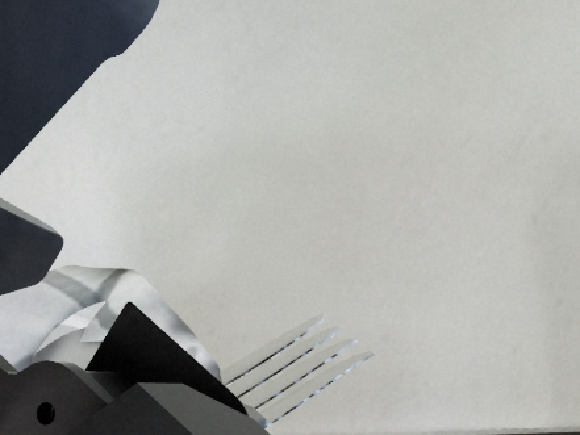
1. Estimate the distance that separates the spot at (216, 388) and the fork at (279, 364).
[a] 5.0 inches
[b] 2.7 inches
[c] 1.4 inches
[a] 5.0 inches
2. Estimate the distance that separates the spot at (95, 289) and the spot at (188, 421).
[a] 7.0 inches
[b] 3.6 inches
[a] 7.0 inches
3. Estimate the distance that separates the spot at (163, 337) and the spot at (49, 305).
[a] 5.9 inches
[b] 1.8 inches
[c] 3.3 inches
[a] 5.9 inches
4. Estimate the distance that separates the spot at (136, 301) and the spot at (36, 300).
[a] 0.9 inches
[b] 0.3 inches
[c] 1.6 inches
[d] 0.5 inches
[a] 0.9 inches
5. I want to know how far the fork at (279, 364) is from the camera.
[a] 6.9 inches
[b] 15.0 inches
[b] 15.0 inches
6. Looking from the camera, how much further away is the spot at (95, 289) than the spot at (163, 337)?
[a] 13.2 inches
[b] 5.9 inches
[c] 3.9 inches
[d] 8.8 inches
[b] 5.9 inches
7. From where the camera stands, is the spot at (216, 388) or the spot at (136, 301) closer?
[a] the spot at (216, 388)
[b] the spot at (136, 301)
[a] the spot at (216, 388)
